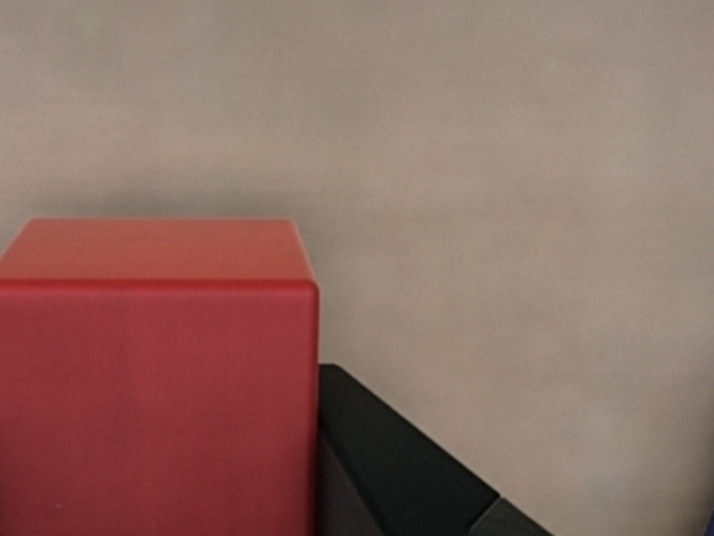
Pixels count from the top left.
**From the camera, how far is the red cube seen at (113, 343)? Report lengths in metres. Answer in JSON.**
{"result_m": 0.100}

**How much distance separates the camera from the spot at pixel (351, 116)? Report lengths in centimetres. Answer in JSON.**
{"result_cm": 14.8}

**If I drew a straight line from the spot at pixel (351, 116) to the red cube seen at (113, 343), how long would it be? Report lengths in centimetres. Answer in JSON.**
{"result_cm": 5.9}

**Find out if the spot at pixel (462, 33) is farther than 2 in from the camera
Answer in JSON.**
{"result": true}

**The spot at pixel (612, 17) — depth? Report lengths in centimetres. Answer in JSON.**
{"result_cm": 14.9}

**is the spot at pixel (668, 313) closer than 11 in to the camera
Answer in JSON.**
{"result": true}

